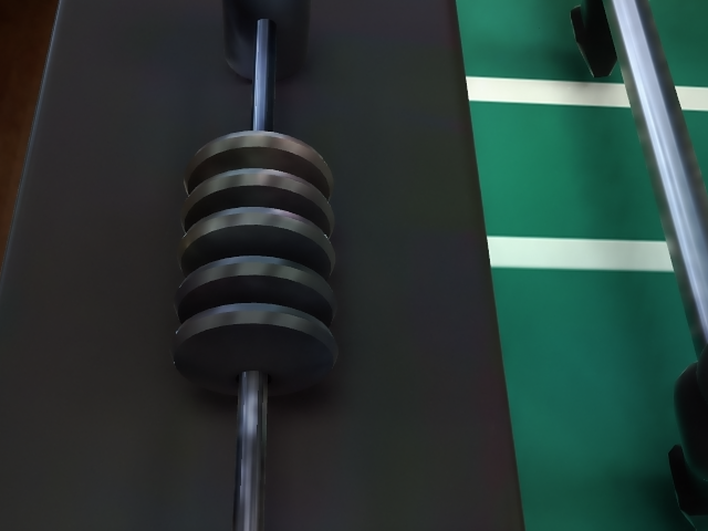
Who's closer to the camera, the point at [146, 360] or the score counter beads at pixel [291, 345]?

The closer one is the score counter beads at pixel [291, 345].

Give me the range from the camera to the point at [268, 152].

Maybe 19.3 centimetres.

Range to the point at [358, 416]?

Approximately 20.0 centimetres.

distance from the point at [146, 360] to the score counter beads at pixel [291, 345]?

Best guess: 4.5 centimetres.

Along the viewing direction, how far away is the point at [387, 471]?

19.4 centimetres or so.

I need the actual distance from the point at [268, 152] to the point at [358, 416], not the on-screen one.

About 6.0 centimetres, straight-line.

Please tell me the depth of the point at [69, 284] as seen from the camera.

Estimated at 21.3 centimetres.

